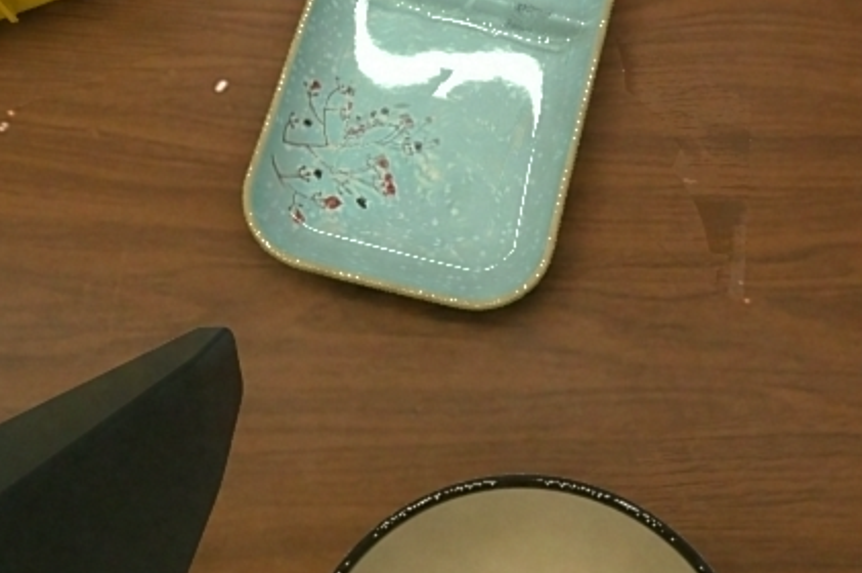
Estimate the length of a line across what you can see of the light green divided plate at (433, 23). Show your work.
True size ~ 13.6 cm
Edge pixels: (291, 45), (583, 118)
Size in pixels = sqrt((583 - 291)**2 + (118 - 45)**2) = 301 px
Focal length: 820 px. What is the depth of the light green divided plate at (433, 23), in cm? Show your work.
Distance = focal length * true size / size in pixels = 820 * 13.6 / 301 = 37.0 cm
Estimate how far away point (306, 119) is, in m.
0.373
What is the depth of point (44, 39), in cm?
38.3
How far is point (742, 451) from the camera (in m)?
0.365
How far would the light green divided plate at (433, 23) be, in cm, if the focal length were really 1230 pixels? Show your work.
Distance = focal length * true size / size in pixels = 1230 * 13.6 / 301 = 55.6 cm
